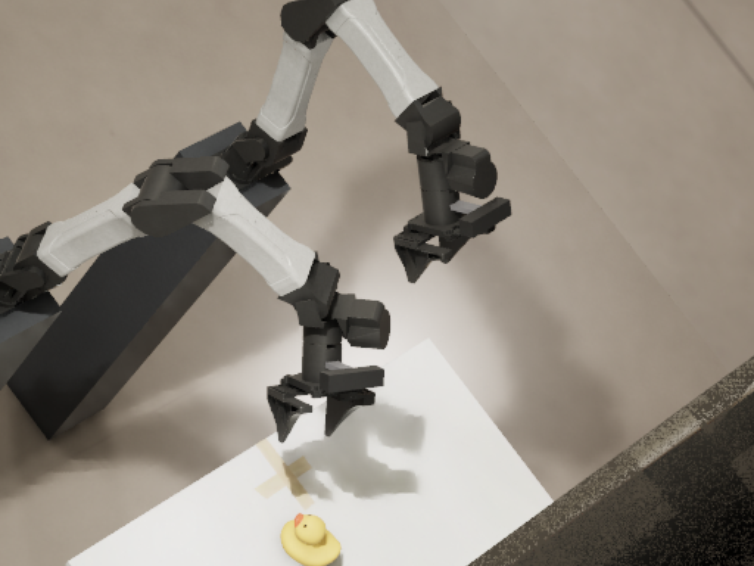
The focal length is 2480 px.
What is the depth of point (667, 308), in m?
5.469
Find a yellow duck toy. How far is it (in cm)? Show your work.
Pixel: (312, 537)
Edges: (292, 520), (326, 565)
Size in pixels = √((326 − 292)² + (565 − 520)²) = 56 px
Physical size ≈ 8.8 cm
Distance from the camera = focal length × physical size / size in pixels = 2480 × 8.8 / 56 = 389.7 cm
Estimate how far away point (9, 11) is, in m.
4.957
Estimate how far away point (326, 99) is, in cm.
526.6
